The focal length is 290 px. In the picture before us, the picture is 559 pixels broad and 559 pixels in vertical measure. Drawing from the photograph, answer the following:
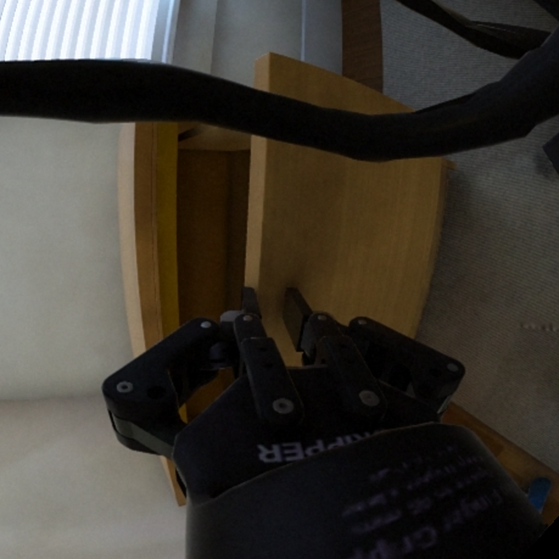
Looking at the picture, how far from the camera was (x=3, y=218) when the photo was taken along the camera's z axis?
19.97 inches

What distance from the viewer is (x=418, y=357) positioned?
10.5 centimetres

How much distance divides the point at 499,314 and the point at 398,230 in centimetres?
66.6

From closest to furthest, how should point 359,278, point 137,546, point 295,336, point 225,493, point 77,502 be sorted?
point 225,493
point 295,336
point 359,278
point 137,546
point 77,502

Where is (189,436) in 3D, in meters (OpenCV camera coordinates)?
(-0.022, 0.041, 0.064)

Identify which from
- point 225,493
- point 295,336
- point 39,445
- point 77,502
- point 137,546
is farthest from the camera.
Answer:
point 39,445

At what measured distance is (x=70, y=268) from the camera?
0.678 metres

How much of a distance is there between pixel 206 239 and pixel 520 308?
0.817 metres

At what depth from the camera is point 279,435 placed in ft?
0.228

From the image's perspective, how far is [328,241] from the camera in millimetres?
180

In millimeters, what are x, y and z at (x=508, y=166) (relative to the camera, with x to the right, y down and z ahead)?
(610, -264, 543)

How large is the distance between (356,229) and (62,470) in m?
0.970

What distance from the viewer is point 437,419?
0.250 feet

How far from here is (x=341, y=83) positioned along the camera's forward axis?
0.145 meters

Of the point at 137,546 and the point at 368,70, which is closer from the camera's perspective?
the point at 137,546

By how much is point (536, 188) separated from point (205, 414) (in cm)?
82.7

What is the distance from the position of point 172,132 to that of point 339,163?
21.3 cm

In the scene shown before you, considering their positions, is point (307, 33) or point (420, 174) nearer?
point (420, 174)

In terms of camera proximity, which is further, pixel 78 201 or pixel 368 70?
pixel 368 70

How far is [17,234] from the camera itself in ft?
1.803

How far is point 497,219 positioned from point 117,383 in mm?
845

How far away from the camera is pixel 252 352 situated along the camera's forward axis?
0.308 ft

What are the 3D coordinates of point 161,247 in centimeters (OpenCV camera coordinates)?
(-13.9, -3.6, 31.7)
